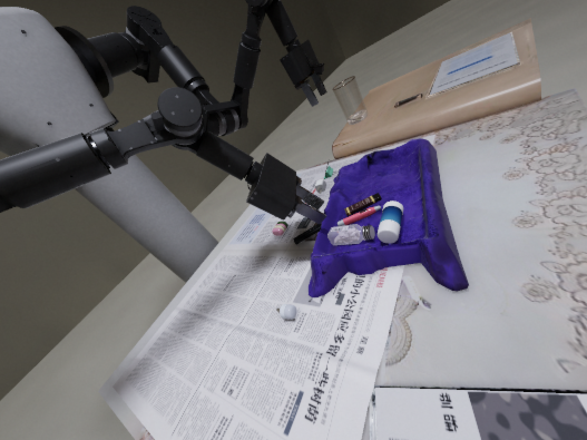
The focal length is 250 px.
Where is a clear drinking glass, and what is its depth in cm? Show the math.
Position in the image: (344, 91)
Opposite edges: (342, 81), (361, 121)
Size in the image = √((361 - 342)² + (121 - 81)²) = 44 px
Actual size ≈ 15.2 cm
Distance = focal length × actual size / size in the image = 250 × 15.2 / 44 = 86.4 cm
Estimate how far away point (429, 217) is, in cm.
39.5
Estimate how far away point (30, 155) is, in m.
0.30
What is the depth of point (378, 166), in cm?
64.4
